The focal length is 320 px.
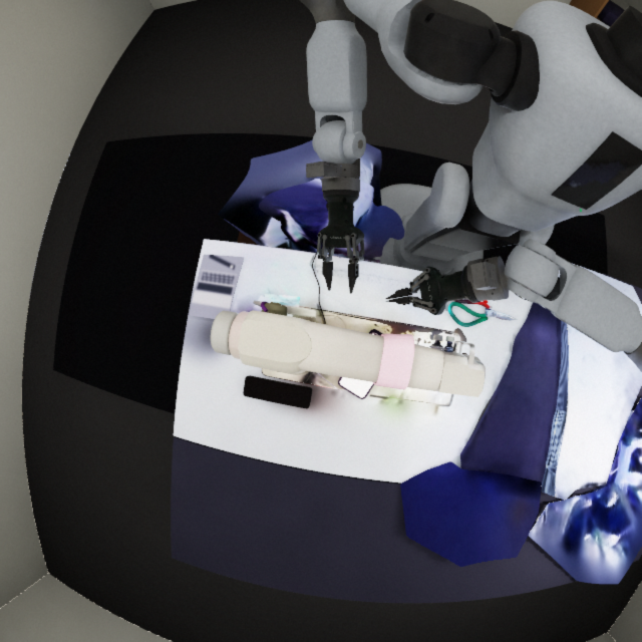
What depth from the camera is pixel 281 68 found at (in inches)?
63.94

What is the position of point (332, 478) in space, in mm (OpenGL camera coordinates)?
(29, -403, -758)

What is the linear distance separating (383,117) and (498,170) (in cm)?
149.5

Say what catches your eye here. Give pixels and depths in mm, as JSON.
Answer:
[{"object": "dark navy fabric", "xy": [498, 435], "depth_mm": 726}, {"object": "cream sewing machine", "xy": [449, 375], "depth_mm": 505}, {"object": "black rectangular block", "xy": [300, 393], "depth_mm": 749}, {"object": "scissors", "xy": [462, 301], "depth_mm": 752}, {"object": "pink fabric scrap", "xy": [396, 372], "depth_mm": 508}]

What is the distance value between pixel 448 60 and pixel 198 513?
1.09 meters

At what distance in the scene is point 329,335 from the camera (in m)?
0.53

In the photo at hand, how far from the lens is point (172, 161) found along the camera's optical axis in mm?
1622

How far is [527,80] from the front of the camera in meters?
0.22

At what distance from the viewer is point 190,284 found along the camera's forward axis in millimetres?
1571

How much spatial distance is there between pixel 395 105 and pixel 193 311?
64.72 inches

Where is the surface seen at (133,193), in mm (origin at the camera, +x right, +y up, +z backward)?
(-1131, 773, -1626)

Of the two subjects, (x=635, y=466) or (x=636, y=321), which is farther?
(x=635, y=466)

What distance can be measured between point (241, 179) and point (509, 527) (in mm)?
1884

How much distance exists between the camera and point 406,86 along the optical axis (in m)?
1.57

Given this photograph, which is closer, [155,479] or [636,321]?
[636,321]

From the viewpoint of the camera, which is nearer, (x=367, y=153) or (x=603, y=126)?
(x=603, y=126)

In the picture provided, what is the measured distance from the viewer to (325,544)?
2.453ft

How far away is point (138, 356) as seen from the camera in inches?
61.78
